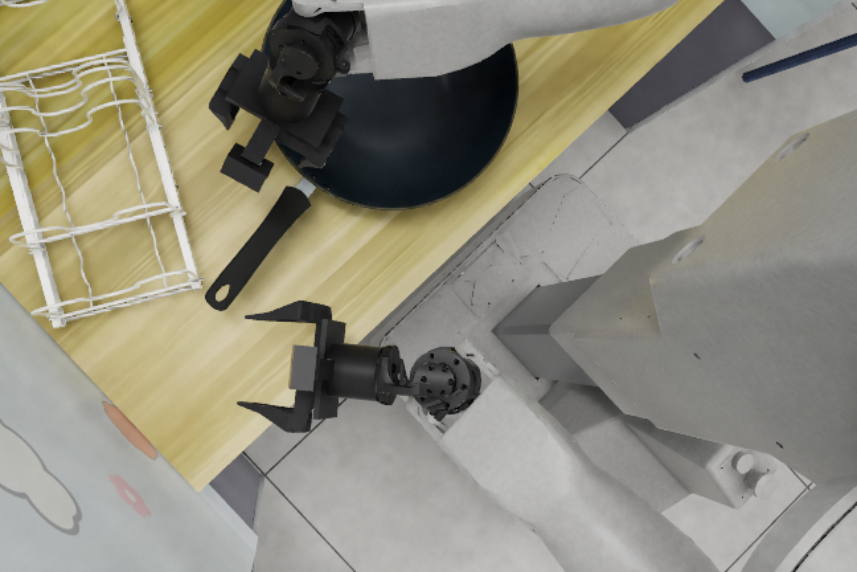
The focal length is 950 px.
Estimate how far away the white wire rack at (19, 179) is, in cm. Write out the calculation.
True size ≈ 18.9 cm
Edges: (4, 163), (158, 121)
Size in the image = sqrt((158 - 4)^2 + (163 - 121)^2) = 160 px
Distance from the camera = focal length * true size / size in the image = 950 * 18.9 / 160 = 112.2 cm
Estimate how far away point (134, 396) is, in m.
1.144
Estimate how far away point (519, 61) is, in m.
1.211
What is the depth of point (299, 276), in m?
1.170
